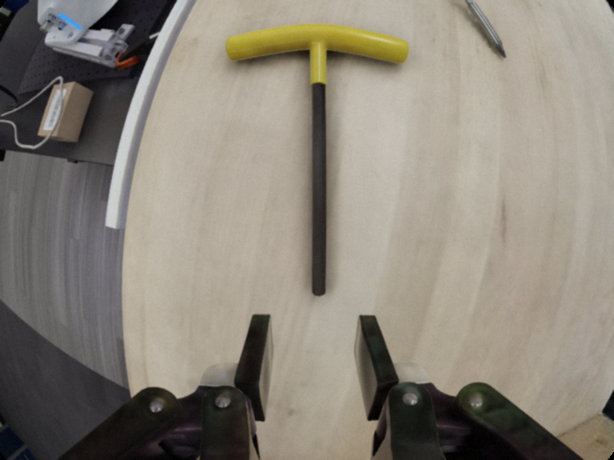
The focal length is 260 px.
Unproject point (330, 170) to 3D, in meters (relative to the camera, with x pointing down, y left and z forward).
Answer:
(-0.038, -0.015, 0.165)

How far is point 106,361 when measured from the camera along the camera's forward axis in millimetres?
1073

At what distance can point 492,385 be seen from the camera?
6.83 inches

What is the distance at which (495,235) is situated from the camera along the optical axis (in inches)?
6.55

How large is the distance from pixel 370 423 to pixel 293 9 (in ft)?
1.151

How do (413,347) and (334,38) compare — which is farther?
(413,347)

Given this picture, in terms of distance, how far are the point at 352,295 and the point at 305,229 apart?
0.054 m

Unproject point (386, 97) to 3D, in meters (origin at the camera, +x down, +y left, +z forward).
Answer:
(-0.094, -0.056, 0.162)

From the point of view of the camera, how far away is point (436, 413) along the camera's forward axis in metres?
0.053

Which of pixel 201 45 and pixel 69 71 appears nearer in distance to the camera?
pixel 201 45

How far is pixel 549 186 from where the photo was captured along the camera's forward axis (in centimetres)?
16.3

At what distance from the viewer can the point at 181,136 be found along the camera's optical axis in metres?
0.165

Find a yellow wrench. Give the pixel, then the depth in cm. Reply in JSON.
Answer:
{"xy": [349, 37], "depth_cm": 14.1}

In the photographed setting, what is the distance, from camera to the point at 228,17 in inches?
6.25

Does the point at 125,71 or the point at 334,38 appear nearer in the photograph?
the point at 334,38

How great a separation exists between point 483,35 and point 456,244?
0.202m

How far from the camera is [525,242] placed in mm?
166

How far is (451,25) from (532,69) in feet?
0.335

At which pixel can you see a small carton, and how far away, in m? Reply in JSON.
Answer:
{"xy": [73, 97], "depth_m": 0.255}
